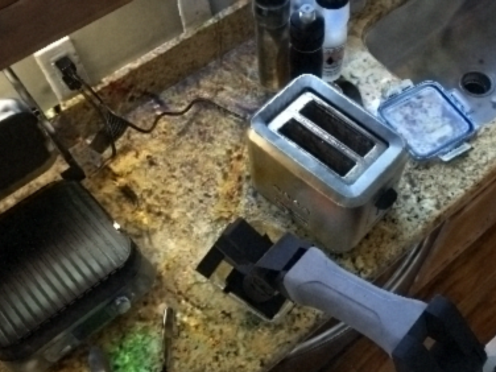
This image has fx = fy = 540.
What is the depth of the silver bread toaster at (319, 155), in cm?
94.3
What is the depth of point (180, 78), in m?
1.208
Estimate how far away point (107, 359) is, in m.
0.936
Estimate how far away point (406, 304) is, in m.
0.610
